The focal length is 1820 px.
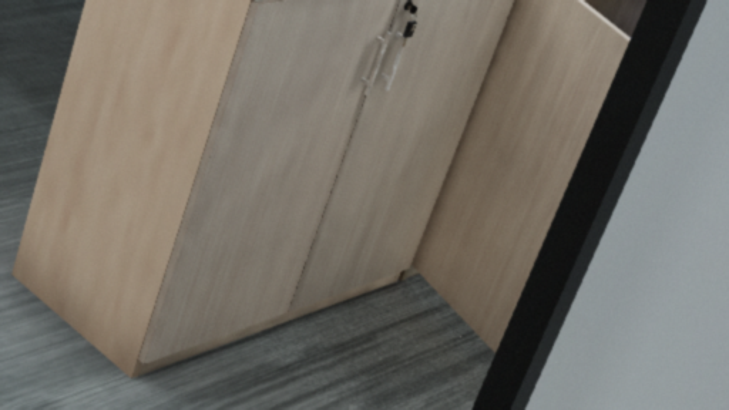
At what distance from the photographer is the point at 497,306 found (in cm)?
411.8

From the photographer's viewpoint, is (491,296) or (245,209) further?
(491,296)

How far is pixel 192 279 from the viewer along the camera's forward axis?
362.9 centimetres

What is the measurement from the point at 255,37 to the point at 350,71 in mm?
364

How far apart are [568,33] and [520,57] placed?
16.1 cm

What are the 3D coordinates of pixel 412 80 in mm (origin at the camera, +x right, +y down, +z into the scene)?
(101, -265, 3861)

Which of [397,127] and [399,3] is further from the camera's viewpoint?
[397,127]

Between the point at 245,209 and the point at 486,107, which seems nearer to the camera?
the point at 245,209

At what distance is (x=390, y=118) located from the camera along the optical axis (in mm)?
3882

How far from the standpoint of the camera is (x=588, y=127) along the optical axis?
3.86 meters

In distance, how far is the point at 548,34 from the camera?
3.95 meters

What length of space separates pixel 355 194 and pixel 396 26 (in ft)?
1.41

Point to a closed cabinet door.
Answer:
(272, 168)

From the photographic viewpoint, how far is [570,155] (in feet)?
12.83

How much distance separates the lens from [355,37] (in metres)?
3.60

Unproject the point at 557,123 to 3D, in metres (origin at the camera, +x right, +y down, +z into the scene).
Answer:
(0.418, -0.177, 3.937)

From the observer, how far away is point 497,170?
4098mm

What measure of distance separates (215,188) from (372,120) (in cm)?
46.1
